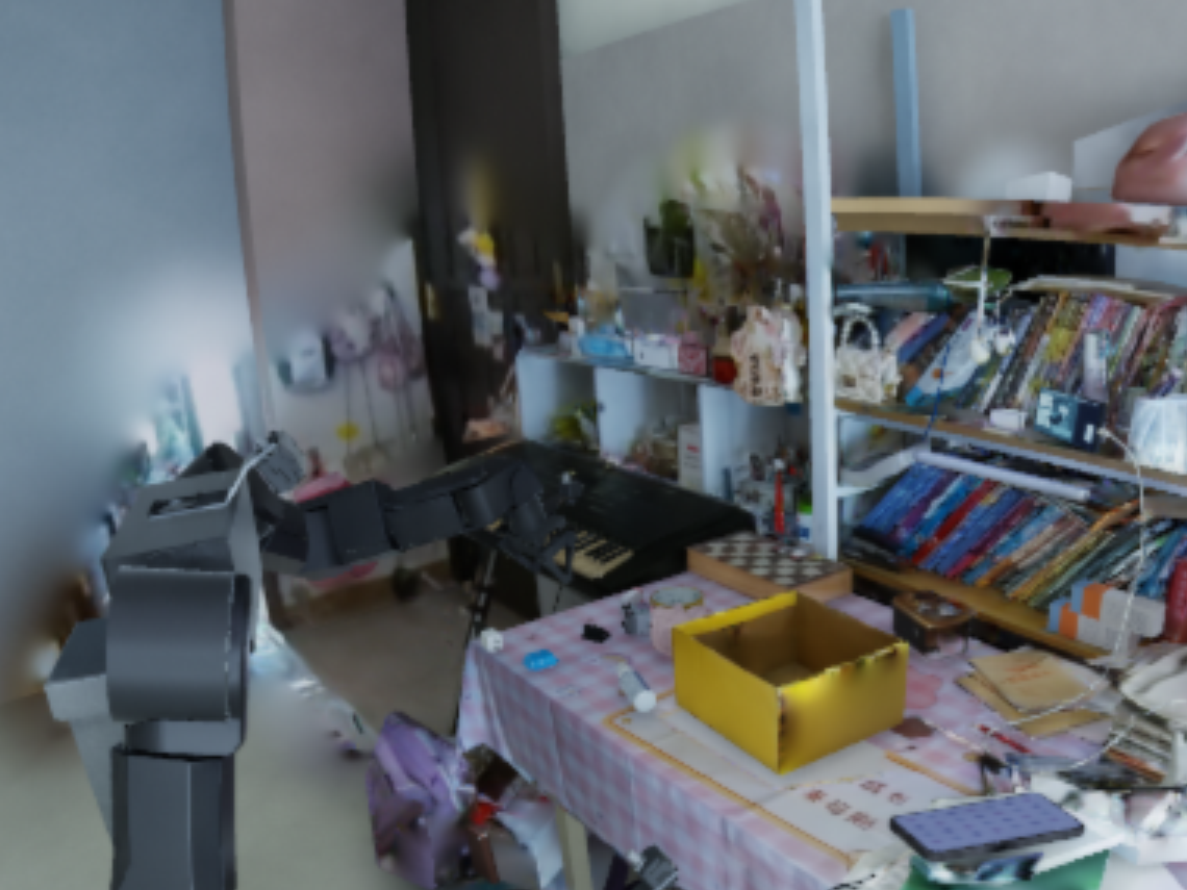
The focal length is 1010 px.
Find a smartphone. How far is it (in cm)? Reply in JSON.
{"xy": [1035, 819], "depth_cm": 96.5}
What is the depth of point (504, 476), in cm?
139.4
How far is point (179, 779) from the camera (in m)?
0.670
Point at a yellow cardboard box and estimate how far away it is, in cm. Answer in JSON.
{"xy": [794, 688], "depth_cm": 115.7}
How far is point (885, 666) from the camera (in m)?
1.230
